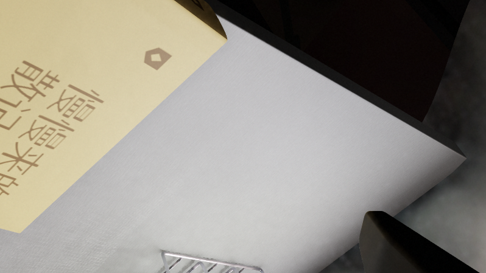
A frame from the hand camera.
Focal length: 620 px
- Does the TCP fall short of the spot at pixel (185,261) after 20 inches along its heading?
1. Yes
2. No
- 2
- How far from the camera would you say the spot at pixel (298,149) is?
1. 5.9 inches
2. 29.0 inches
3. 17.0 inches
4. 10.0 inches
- 3
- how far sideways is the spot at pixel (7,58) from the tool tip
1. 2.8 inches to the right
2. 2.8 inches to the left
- 2
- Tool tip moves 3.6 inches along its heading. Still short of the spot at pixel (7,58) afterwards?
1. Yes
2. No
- 1
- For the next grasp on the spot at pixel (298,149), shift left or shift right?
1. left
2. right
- 2
